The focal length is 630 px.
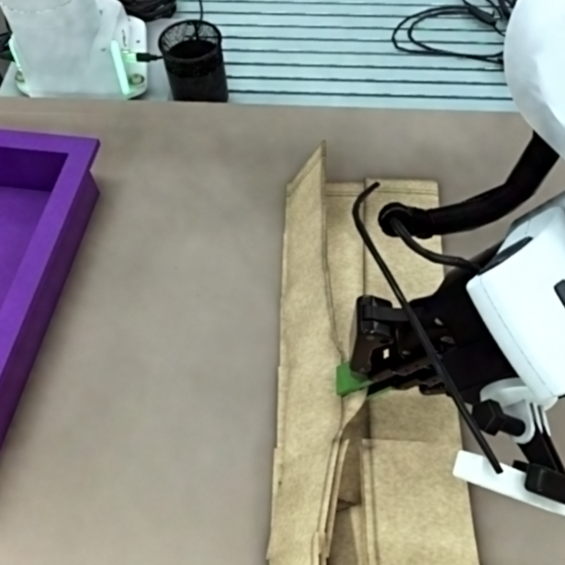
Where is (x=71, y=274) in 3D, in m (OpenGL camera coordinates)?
(-0.203, 0.008, -0.612)

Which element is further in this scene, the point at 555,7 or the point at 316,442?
the point at 316,442

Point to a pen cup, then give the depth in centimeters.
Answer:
[186,54], 89.8 centimeters

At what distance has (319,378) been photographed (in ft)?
1.646

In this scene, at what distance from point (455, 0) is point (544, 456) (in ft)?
2.966

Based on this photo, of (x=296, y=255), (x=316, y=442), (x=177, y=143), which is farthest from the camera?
(x=177, y=143)

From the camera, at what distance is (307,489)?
17.83 inches

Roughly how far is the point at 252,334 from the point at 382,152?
253 mm

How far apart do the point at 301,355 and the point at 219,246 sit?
0.506 ft

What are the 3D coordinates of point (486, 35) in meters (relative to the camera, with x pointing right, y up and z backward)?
(0.318, 0.384, -0.971)

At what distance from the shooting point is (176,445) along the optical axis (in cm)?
52.3

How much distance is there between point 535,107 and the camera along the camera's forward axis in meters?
0.264

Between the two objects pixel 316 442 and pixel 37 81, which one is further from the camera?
pixel 37 81

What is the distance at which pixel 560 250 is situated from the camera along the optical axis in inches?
11.52

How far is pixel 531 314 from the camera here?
0.275m

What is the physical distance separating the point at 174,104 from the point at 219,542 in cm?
47.5

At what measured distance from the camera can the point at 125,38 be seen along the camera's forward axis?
0.925 m

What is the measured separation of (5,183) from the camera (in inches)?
25.97
